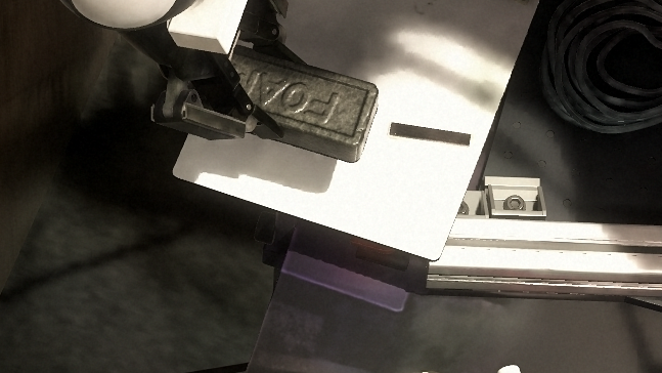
What depth does the camera see pixel <230, 323> at?
=> 3.28 m
What depth does the camera see pixel <631, 80> at?
=> 2.45 m
What depth does the camera see pixel <258, 152> at?
=> 2.36 m
What depth does the camera see pixel <45, 102> at?
=> 3.19 m
What depth does the camera see pixel <347, 51> at?
=> 2.40 m
What depth does the camera see pixel <599, 180> at?
=> 2.41 m
Depth of pixel <234, 318> from the viewer?
=> 3.28 m
